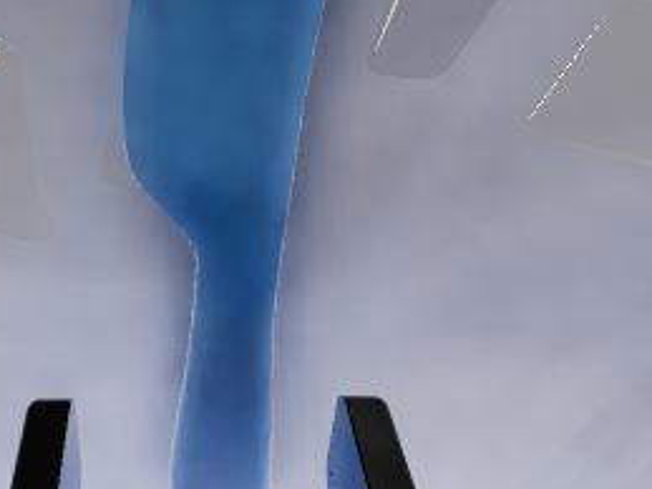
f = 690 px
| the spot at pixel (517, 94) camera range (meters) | 0.096 |
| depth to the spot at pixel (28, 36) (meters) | 0.075 |
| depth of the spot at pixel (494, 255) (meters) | 0.121 |
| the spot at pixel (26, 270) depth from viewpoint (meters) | 0.105 |
